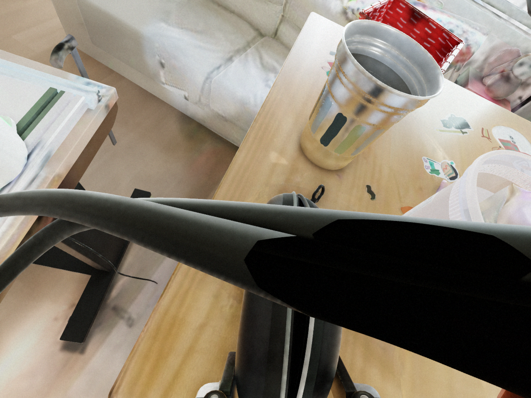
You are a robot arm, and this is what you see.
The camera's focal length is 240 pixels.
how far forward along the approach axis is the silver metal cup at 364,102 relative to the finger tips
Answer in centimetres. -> 2.3 cm
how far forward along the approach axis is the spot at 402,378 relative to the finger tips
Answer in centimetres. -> 4.0 cm
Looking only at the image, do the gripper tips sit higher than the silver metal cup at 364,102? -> no
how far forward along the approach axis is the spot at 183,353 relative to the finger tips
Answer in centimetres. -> 0.7 cm
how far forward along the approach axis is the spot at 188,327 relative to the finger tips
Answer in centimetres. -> 1.5 cm
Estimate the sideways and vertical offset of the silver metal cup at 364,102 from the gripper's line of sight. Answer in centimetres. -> 6.9 cm right and 19.4 cm up
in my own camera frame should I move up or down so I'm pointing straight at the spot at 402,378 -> down
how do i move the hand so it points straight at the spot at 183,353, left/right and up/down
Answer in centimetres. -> 7.2 cm left and 0.1 cm up
